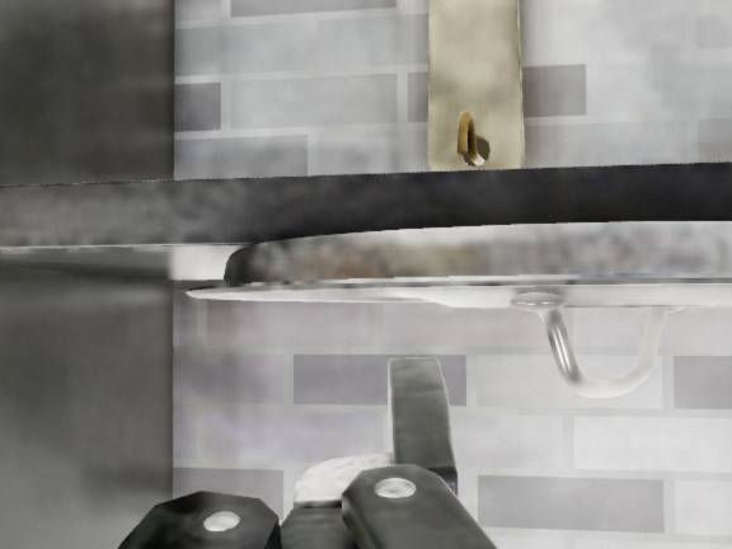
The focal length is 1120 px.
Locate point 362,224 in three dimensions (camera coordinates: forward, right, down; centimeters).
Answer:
(14.3, 0.0, -0.6)

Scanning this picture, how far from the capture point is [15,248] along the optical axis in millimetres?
155

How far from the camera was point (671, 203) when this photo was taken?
0.134 metres

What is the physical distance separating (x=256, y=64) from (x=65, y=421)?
102mm

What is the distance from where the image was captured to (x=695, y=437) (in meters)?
0.251

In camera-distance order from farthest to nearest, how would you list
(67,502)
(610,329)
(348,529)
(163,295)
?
(163,295) → (610,329) → (67,502) → (348,529)

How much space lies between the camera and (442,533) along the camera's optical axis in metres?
0.110

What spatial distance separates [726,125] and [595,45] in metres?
0.035

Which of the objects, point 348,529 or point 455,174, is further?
point 455,174

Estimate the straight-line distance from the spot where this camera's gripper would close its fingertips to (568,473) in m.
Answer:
0.095

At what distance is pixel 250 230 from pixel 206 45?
14.9 cm

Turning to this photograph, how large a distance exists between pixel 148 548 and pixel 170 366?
0.570ft

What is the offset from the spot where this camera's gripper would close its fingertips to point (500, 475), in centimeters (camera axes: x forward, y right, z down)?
(9.4, -0.3, 2.7)

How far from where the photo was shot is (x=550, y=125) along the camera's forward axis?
262 mm

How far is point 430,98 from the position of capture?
0.847ft

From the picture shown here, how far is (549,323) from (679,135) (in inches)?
5.15

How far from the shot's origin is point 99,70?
0.247 metres

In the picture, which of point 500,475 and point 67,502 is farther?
point 500,475

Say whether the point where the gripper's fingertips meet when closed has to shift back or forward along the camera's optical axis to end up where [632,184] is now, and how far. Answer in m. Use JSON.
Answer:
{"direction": "back", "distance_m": 0.033}

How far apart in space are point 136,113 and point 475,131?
79mm

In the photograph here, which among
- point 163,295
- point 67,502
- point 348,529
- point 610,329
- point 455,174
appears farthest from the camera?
point 163,295

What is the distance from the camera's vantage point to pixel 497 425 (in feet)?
0.861

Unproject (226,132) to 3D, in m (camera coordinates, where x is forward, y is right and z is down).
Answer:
(0.282, -0.035, -0.035)

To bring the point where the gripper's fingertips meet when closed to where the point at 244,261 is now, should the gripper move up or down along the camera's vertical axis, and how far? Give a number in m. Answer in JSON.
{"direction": "up", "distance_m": 0.022}

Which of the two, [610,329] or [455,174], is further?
[610,329]

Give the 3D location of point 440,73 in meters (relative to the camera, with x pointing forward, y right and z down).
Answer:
(0.258, 0.017, -0.046)

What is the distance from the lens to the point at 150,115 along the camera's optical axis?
272mm
